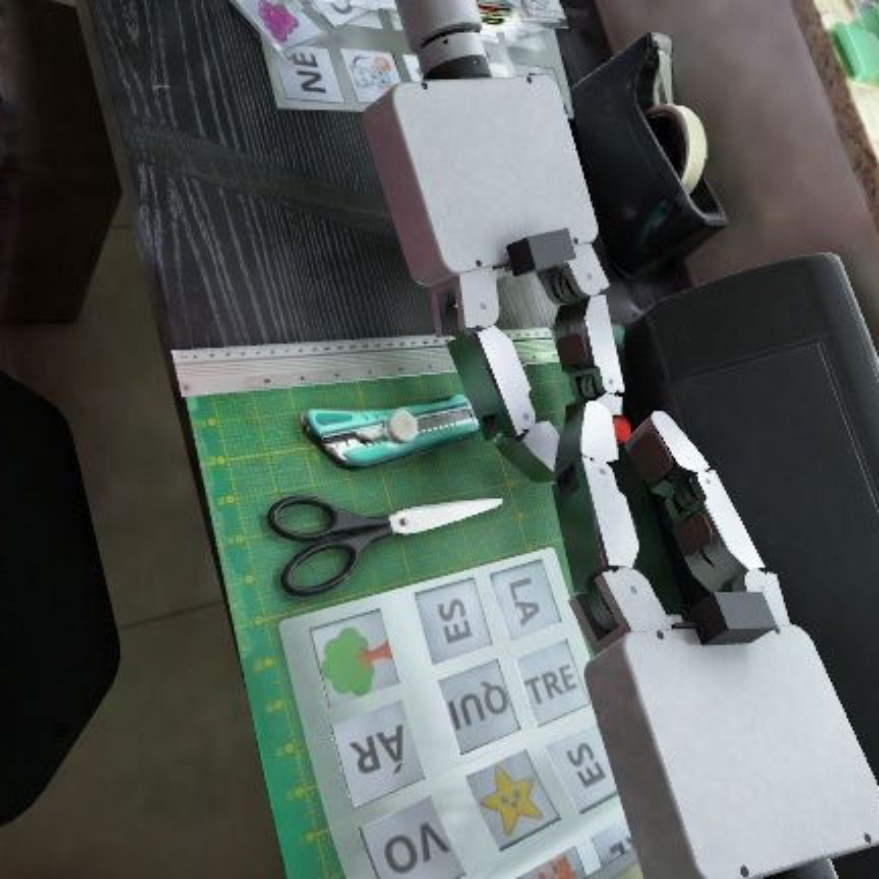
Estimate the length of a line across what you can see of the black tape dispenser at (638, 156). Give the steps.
Real size ≈ 20.3 cm
Edge pixels: (608, 61), (675, 270)
Size in the image = √((675 − 608)² + (270 − 61)²) = 219 px
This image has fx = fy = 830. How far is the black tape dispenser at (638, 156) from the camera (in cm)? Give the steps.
Depth = focal length × real size / size in the image = 830 × 20.3 / 219 = 76.9 cm
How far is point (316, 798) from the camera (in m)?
0.486
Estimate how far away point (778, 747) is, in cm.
45.0
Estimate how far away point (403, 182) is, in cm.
54.2
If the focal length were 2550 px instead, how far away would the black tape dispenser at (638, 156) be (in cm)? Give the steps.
Depth = focal length × real size / size in the image = 2550 × 20.3 / 219 = 236.4 cm
